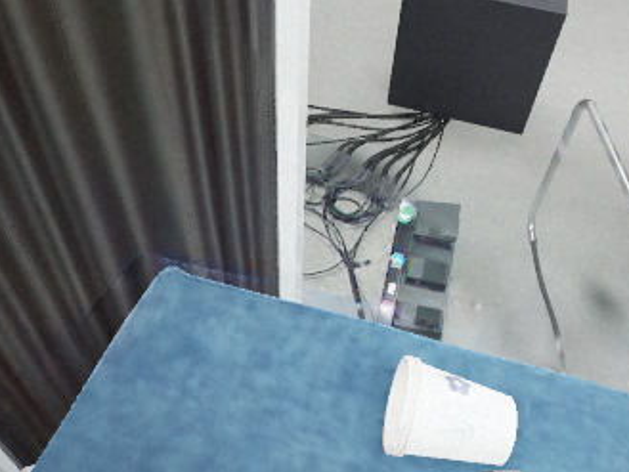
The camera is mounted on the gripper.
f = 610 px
For this image, determine the depth of the white cup located at (475, 421). Use a full sentence. The depth of the white cup located at (475, 421) is 451 millimeters.
Estimate the distance from the camera to the paper cup located at (390, 430). Use a full sentence. The paper cup located at (390, 430) sits 502 millimeters from the camera.
Estimate how far from the lens the spot at pixel (417, 402) is. Use a full sentence. The spot at pixel (417, 402) is at a depth of 445 millimeters.
How far is it from the white cup located at (475, 421) over to the paper cup located at (390, 430)? Use a full sentence. Going straight from the white cup located at (475, 421) to the paper cup located at (390, 430) covers 78 millimeters.
Does the spot at pixel (582, 467) or the spot at pixel (601, 132) sit farther from the camera? Use a full sentence. Between the spot at pixel (582, 467) and the spot at pixel (601, 132), the greater distance from the camera belongs to the spot at pixel (601, 132).
Tell me the distance between the camera and the spot at pixel (505, 77). Use a full sentence. The spot at pixel (505, 77) lies at roughly 1681 millimeters from the camera.
What's the camera depth reading for the spot at pixel (375, 163)? Use a full sentence. The distance between the lens and the spot at pixel (375, 163) is 1686 millimeters.
Checking: how far is the spot at pixel (151, 413) from my camera right now? Use a full sentence. Judging by eye, the spot at pixel (151, 413) is 512 millimeters from the camera.
